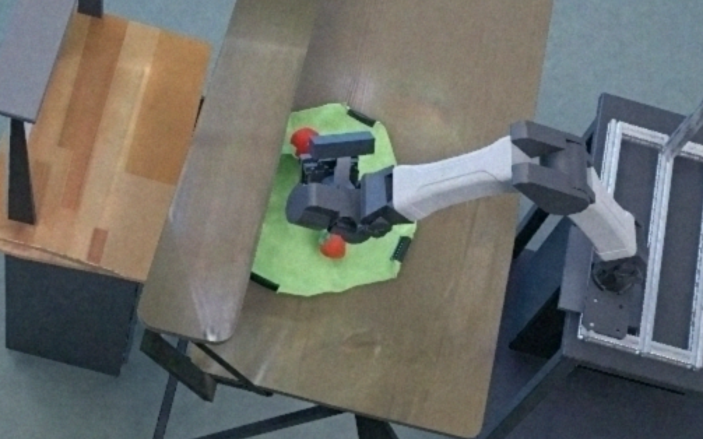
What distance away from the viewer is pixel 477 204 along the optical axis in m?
2.43

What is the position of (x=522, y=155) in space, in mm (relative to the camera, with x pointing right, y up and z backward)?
(223, 83, -2041)

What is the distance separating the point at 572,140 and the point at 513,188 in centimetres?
10.4

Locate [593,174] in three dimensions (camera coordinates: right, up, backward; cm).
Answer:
(32.4, 6.1, -209.3)

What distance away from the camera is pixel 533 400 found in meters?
2.55

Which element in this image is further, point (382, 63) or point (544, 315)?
point (544, 315)

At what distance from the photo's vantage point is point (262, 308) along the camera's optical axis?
2290 mm

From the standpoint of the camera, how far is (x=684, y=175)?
8.214ft

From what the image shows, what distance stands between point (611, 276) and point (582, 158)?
32.7cm

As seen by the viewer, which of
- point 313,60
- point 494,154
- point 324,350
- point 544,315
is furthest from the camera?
point 544,315

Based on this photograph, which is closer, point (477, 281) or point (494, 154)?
point (494, 154)

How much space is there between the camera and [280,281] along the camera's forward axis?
2304 millimetres

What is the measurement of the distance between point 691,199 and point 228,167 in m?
0.76

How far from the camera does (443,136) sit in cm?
246.9

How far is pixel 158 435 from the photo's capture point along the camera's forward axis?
2801mm

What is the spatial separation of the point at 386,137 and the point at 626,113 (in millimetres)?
403

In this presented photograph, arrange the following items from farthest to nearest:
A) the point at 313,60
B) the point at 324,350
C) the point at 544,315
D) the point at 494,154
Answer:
the point at 544,315
the point at 313,60
the point at 324,350
the point at 494,154

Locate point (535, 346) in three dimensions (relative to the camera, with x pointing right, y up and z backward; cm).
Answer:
(34.6, -23.7, -292.9)

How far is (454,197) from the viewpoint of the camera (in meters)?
2.08

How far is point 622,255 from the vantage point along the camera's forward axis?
222.5 centimetres

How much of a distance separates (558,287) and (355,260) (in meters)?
0.50

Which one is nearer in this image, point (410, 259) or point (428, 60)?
point (410, 259)

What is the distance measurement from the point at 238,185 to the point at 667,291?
694 millimetres
